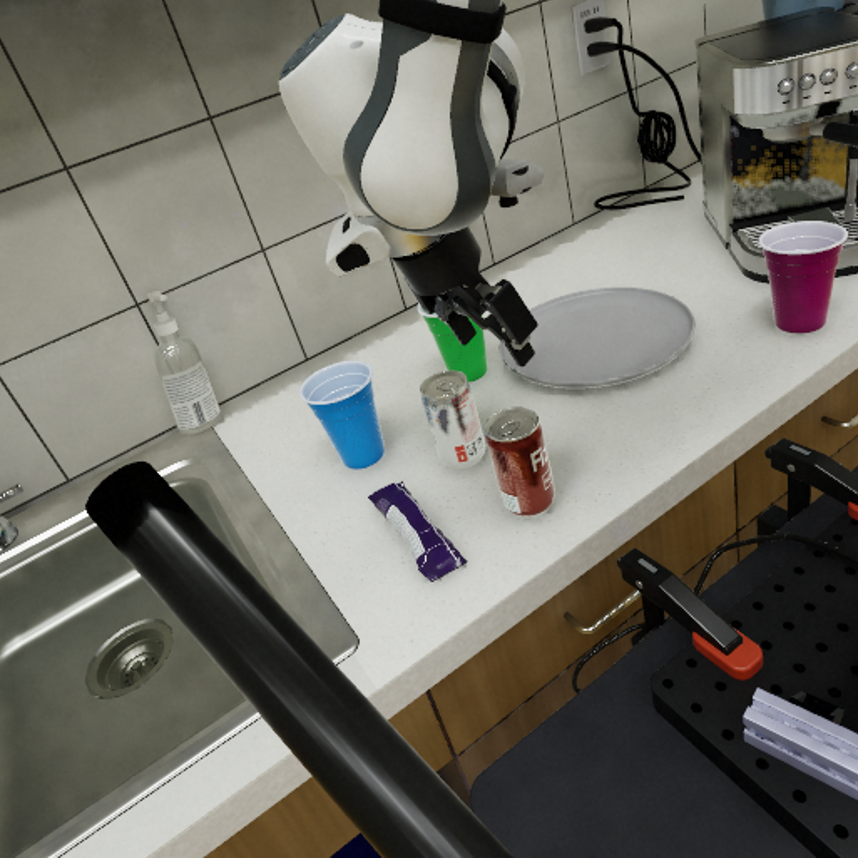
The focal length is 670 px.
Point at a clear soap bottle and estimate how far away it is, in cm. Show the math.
Location: (193, 410)
Endpoints: (168, 334), (203, 431)
Span in the image = sqrt((203 - 168)**2 + (431 - 334)**2) = 103 px
Real span ~ 15.2 cm
Distance from the camera = focal length * real span / span in the image = 670 * 15.2 / 103 = 98.9 cm
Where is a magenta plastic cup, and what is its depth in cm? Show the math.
Location: (801, 266)
Endpoints: (803, 221), (803, 332)
Span in the image = 332 - 221 = 111 px
Real span ~ 13.6 cm
Distance from the camera = focal length * real span / span in the image = 670 * 13.6 / 111 = 82.1 cm
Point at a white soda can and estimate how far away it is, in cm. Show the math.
Location: (449, 425)
Endpoints: (439, 373), (468, 467)
Span in the image = sqrt((468 - 439)**2 + (467 - 373)**2) = 98 px
Real span ~ 11.3 cm
Distance from the camera = focal length * real span / span in the image = 670 * 11.3 / 98 = 77.3 cm
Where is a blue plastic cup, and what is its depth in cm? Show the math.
Location: (338, 387)
Endpoints: (333, 364), (349, 467)
Span in the image = sqrt((349 - 333)**2 + (467 - 364)**2) = 104 px
Real span ~ 13.0 cm
Distance from the camera = focal length * real span / span in the image = 670 * 13.0 / 104 = 83.8 cm
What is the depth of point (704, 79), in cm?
103.5
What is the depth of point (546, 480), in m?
0.67
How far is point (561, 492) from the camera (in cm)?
70.6
